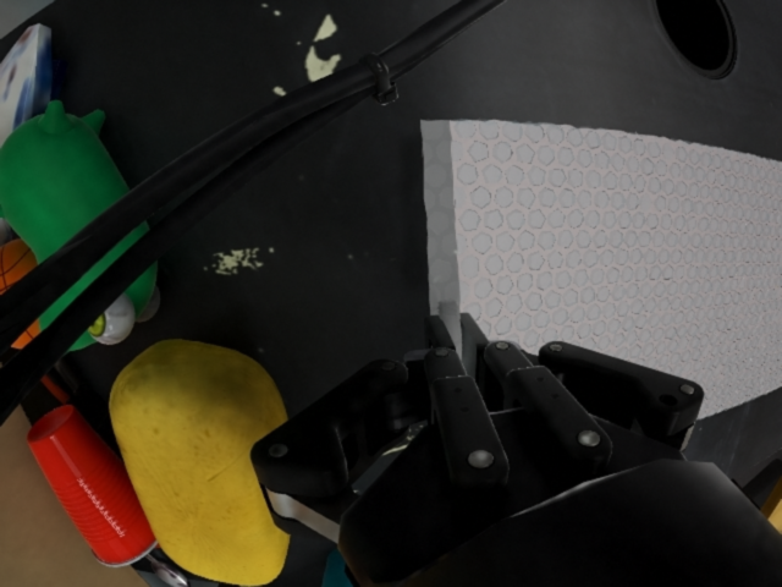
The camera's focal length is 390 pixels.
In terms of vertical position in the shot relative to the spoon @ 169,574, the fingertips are further up.
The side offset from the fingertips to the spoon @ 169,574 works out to 0.238 m to the left.
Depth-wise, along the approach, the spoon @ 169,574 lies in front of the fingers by 0.023 m.
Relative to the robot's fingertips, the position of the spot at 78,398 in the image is lower.
